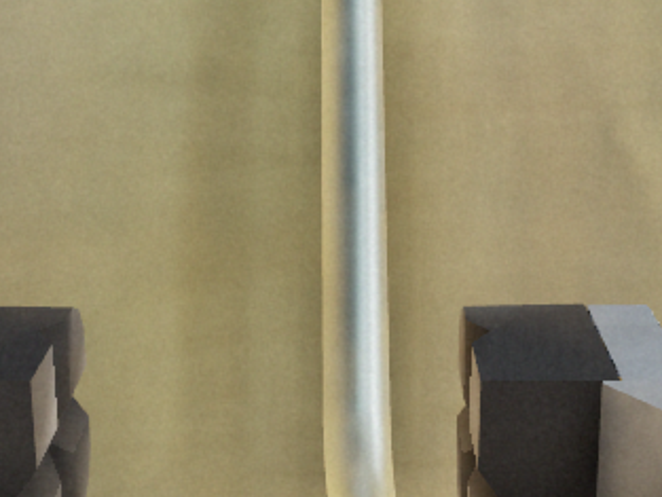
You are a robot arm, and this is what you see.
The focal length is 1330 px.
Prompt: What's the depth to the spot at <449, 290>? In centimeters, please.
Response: Depth: 18.3 cm.

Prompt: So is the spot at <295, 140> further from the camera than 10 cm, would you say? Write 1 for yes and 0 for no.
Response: 1

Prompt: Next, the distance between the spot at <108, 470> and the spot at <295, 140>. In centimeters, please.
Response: Around 5.2 cm.

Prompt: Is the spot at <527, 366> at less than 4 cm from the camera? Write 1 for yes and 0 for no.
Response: 0

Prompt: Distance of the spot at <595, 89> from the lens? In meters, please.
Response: Depth: 0.186 m.

